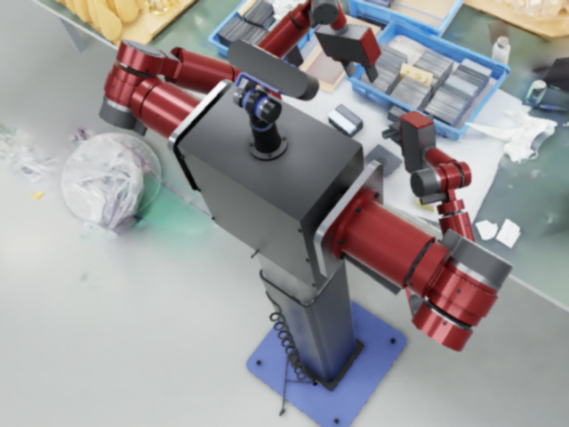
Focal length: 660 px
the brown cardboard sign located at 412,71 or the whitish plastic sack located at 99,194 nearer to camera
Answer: The brown cardboard sign.
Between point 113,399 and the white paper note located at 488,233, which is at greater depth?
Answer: Point 113,399.
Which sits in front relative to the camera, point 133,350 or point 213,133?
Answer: Point 213,133.
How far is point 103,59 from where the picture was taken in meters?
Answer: 3.13 metres.
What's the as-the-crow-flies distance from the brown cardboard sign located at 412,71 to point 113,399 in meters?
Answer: 1.52 metres.
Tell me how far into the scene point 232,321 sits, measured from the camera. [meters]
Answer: 2.43 metres.
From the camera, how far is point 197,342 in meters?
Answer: 2.41 metres.
